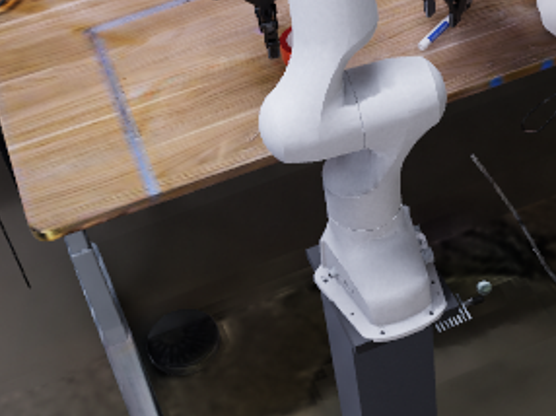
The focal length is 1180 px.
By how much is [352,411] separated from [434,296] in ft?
1.402

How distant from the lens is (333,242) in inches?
69.13

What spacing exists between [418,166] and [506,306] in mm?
507

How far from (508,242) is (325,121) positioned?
151.0cm

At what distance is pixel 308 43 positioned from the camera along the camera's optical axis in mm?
1499

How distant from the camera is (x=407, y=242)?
1733 millimetres

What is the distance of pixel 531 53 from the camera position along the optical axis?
2118 mm

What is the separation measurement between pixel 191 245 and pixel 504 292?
2.660 ft

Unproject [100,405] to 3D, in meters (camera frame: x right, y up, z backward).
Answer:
(-0.415, -0.462, -2.785)

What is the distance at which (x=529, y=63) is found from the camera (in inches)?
82.79

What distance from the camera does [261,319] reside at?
2.882 m

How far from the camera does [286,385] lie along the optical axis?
2.751m

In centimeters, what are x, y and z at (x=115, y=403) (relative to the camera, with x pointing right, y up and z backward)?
(-37.8, -45.7, -278.3)

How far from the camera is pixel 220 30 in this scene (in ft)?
7.436

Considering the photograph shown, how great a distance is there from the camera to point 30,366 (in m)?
2.884

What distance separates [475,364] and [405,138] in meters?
1.264

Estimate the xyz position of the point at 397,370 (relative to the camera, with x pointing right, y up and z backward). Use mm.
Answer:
(200, -272, -1966)
